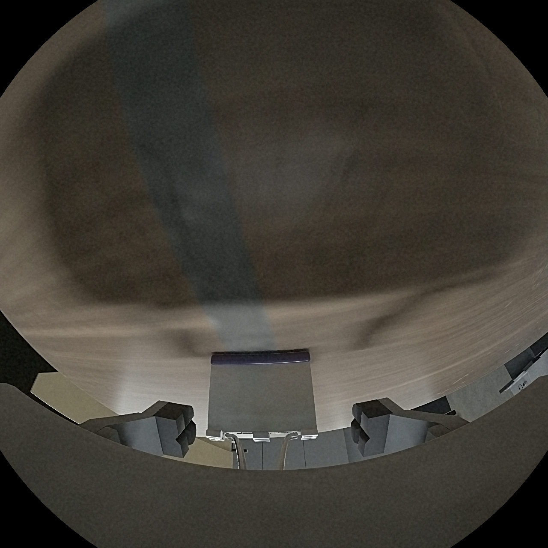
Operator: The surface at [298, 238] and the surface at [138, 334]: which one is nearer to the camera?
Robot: The surface at [298, 238]
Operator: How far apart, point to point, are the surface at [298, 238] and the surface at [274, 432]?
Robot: Around 0.073 m
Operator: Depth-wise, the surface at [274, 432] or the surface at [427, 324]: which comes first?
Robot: The surface at [274, 432]
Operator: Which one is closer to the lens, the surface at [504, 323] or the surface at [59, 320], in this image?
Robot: The surface at [59, 320]
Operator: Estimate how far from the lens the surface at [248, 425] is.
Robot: Around 0.075 m
